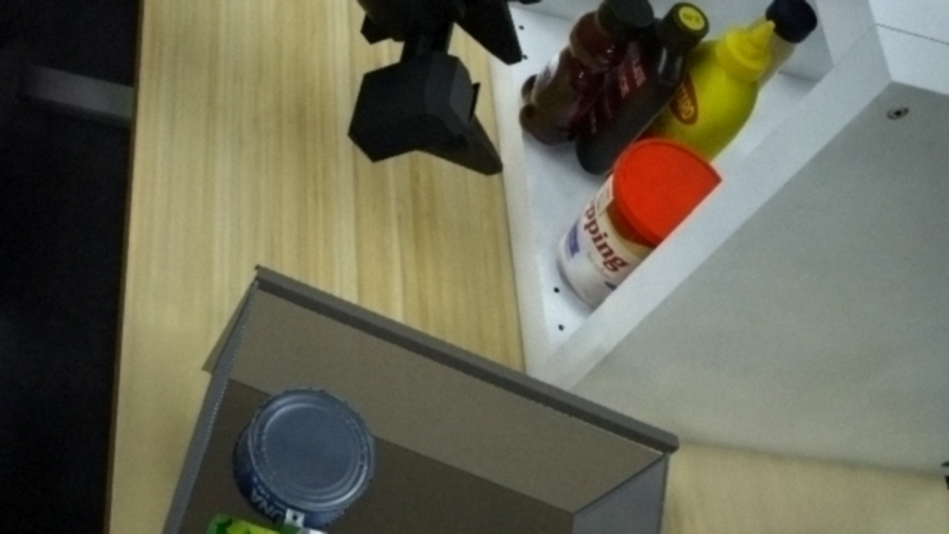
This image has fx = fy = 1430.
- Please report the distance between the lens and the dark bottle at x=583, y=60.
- 105.6 cm
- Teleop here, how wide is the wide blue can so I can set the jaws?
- 9.2 cm
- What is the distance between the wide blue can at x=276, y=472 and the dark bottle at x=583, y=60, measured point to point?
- 38.6 cm
